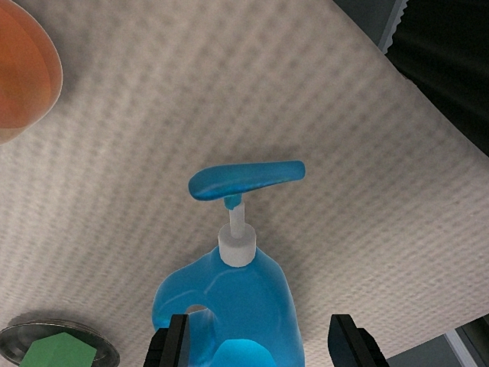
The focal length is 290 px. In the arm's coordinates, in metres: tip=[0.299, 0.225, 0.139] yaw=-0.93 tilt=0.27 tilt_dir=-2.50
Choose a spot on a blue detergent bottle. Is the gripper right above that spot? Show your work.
Blue detergent bottle: pixel (243, 290)
Going straight down, the gripper lands at: (247, 188)
Gap right in the picture ≈ -0.004 m
Gap up in the picture ≈ -0.057 m
Picture right, in the arm's axes = (cos(yaw), sin(yaw)) = (cos(-0.93), sin(-0.93)) = (0.598, -0.802)
Picture up, in the arm's axes = (-sin(yaw), cos(yaw)) = (0.802, 0.598)
Move = gap right * picture right + gap up * picture up = -0.004 * (0.598, -0.802) + (-0.057) * (0.802, 0.598) = (-0.048, -0.031) m
Goal = tip + move = (0.299, 0.225) + (-0.048, -0.031) = (0.251, 0.194) m
Distance to move = sqrt((-0.048)^2 + (-0.031)^2) = 0.057 m
Lined up (within 0.02 m)? 0.057 >= 0.02, so no
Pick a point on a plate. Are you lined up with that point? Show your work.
Plate: pixel (11, 341)
Going straight down, the gripper lands at: (247, 188)
Gap right in the picture ≈ -0.276 m
Gap up in the picture ≈ -0.227 m
Picture right, in the arm's axes = (cos(yaw), sin(yaw)) = (cos(-0.93), sin(-0.93)) = (0.598, -0.802)
Picture up, in the arm's axes = (-sin(yaw), cos(yaw)) = (0.802, 0.598)
Move = gap right * picture right + gap up * picture up = -0.276 * (0.598, -0.802) + (-0.227) * (0.802, 0.598) = (-0.347, 0.086) m
Goal = tip + move = (0.299, 0.225) + (-0.347, 0.086) = (-0.048, 0.311) m
Distance to move = sqrt((-0.347)^2 + 0.086^2) = 0.357 m
Lined up (within 0.02 m)? 0.357 >= 0.02, so no
